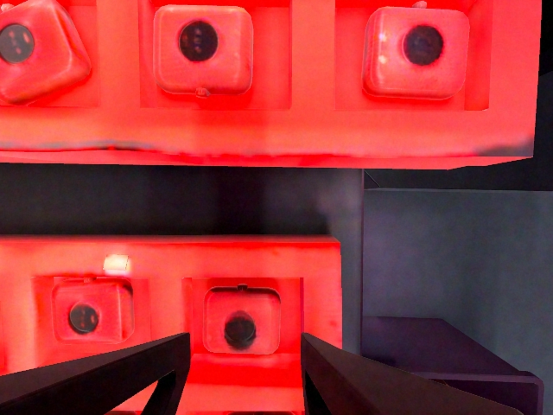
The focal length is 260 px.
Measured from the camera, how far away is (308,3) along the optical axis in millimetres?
99

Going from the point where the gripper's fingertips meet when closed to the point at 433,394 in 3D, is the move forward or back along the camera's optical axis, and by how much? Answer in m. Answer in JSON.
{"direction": "back", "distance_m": 0.063}

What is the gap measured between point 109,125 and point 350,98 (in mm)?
101

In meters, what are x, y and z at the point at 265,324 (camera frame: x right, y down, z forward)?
(-0.006, 0.060, 0.133)

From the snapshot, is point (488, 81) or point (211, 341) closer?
point (488, 81)

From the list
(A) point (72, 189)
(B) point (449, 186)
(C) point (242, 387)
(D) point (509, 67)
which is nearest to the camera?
(D) point (509, 67)

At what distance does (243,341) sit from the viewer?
132mm

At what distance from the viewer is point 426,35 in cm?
10.1

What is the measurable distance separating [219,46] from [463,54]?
9.8 cm

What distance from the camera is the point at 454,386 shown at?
840mm

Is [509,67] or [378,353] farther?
[378,353]

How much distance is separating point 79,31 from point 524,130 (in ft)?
0.625

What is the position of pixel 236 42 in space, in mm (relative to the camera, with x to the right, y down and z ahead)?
(-16, -66, 104)

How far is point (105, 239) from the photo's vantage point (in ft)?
0.450

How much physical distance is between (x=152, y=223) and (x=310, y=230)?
9.5cm

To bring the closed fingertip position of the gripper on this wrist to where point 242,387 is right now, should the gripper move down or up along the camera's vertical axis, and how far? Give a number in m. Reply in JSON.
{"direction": "down", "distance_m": 0.037}

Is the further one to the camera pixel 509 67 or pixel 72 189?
pixel 72 189

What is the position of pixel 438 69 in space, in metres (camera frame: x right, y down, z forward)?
(0.065, -0.055, 0.103)

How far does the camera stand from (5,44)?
0.104 m

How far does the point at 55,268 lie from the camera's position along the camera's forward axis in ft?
0.427

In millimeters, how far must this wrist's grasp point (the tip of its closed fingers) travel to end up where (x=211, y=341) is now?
42

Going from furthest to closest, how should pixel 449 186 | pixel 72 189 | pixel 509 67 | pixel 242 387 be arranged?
pixel 449 186 → pixel 72 189 → pixel 242 387 → pixel 509 67

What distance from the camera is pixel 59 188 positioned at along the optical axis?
0.154 meters

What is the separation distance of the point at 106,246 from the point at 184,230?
40 millimetres

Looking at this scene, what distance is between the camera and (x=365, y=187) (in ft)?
2.403

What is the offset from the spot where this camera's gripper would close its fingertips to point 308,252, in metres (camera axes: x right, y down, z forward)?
(0.028, -0.033, 0.027)

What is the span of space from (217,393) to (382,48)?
17.7cm
